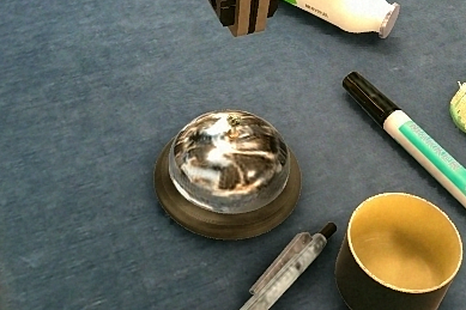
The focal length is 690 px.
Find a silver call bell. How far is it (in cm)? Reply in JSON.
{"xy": [219, 181], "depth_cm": 35.4}
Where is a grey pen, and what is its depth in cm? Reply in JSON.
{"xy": [298, 253], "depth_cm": 35.7}
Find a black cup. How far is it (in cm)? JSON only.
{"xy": [416, 250], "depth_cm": 37.3}
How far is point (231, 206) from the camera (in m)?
0.358
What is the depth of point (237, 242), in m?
0.368
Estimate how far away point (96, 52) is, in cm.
45.4
